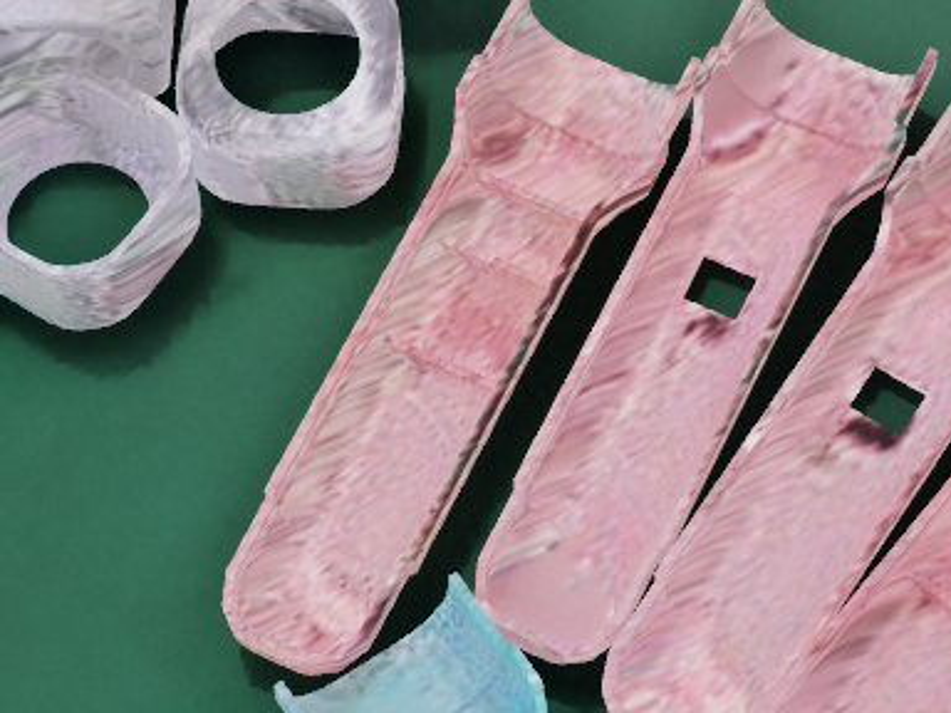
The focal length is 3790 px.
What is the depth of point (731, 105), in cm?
46.9
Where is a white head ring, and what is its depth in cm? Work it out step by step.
Pixel: (139, 132)
Endpoints: (100, 67), (100, 326)
Size in pixels = 326 - 67 = 259 px
Physical size ≈ 3.1 cm
Distance = focal length · physical size / size in pixels = 3790 · 3.1 / 259 = 45.4 cm
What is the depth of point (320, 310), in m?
0.460
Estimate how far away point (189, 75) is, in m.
0.455
